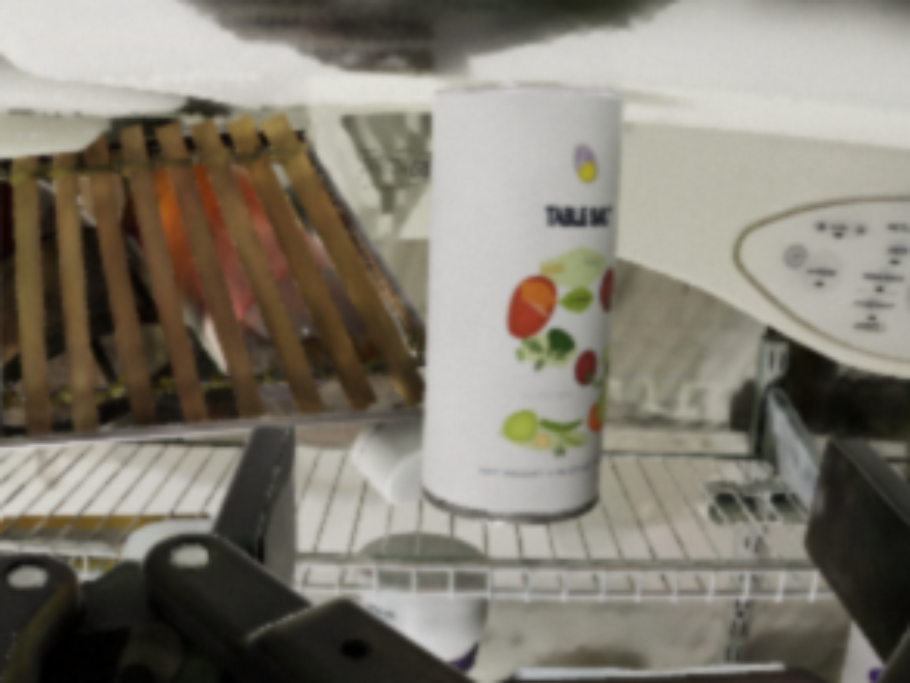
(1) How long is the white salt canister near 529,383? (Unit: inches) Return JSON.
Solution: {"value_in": 3.6}
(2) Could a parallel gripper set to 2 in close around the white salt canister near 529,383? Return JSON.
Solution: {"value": true}
